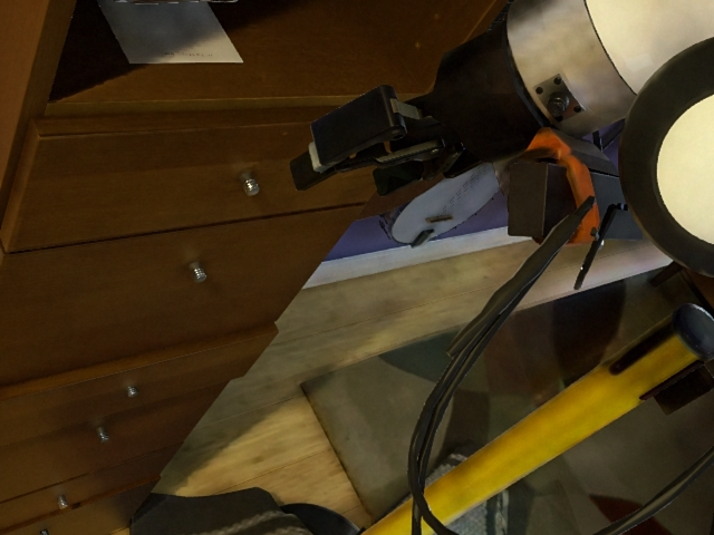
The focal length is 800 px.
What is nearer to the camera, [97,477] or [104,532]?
[97,477]

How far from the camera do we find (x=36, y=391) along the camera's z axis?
775 millimetres

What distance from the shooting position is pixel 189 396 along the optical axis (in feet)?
3.396

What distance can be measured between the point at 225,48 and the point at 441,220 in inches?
47.94

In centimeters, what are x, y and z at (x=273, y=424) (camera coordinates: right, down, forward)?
(-18.1, 34.1, 174.8)

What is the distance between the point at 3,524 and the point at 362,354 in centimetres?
101.5

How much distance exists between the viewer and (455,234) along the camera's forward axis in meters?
2.298

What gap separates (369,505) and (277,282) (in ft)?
3.303

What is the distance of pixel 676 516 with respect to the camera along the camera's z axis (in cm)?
216.9

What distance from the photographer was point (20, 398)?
76.7 cm

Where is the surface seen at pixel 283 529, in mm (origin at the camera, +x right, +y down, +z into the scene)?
(-132, 476, 1455)

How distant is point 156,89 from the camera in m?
0.552

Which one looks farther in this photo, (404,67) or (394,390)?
(394,390)

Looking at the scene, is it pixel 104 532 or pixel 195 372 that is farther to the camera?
pixel 104 532

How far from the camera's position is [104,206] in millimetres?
590

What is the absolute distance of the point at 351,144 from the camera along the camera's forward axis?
1.540 feet

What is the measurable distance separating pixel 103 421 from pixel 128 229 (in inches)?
16.31
